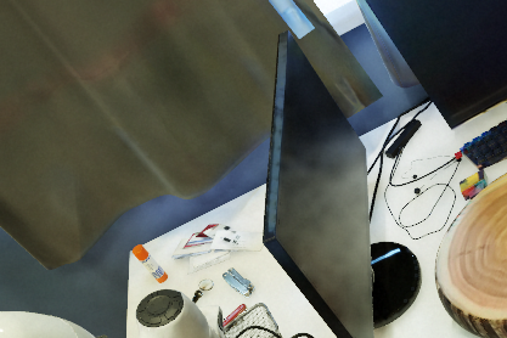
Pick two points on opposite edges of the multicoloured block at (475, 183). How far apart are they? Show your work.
Physical size ≈ 6.0 cm
Edge pixels: (461, 192), (487, 177)
Size in pixels = √((487 − 461)² + (192 − 177)²) = 30 px
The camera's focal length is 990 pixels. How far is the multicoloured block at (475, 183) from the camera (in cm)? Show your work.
Depth = focal length × physical size ÷ size in pixels = 990 × 6.0 ÷ 30 = 198.0 cm
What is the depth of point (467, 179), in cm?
191.3
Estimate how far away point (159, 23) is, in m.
1.948
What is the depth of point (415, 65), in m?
1.934
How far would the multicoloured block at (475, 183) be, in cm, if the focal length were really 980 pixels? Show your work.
Depth = focal length × physical size ÷ size in pixels = 980 × 6.0 ÷ 30 = 196.0 cm
